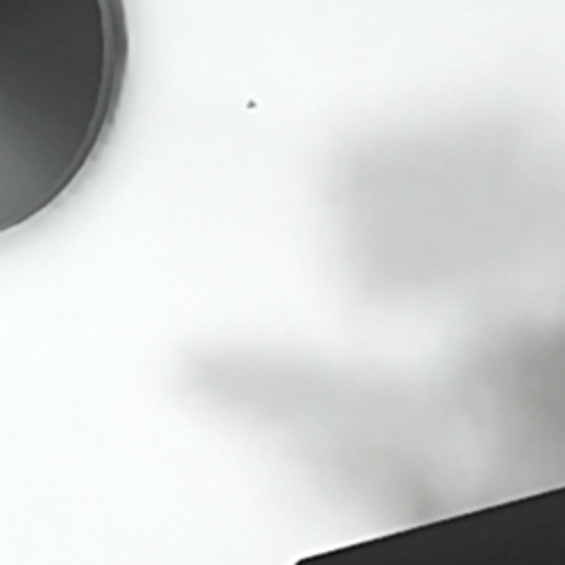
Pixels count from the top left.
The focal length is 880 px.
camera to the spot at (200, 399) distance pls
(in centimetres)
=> 20.4cm
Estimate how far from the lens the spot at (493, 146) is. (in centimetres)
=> 19.4cm
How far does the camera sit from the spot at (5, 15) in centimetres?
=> 19.0cm
